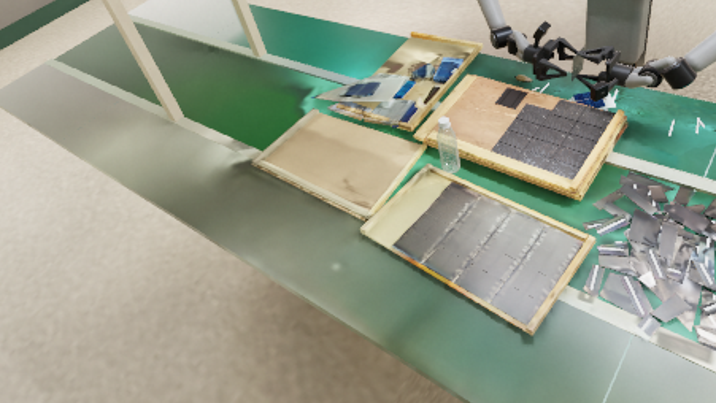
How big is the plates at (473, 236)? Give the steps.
Real size ≈ 37.4 cm
Opposite edges: (427, 209), (555, 284)
Apparent size = √((555 - 427)² + (284 - 209)²) = 148 px
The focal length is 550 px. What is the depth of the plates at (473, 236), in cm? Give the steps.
Depth = focal length × real size / apparent size = 550 × 37.4 / 148 = 139.0 cm
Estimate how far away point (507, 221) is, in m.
1.381
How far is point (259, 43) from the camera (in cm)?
225.2
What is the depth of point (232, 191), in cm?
168.9
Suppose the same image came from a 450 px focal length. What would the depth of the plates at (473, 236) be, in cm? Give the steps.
Depth = focal length × real size / apparent size = 450 × 37.4 / 148 = 113.7 cm
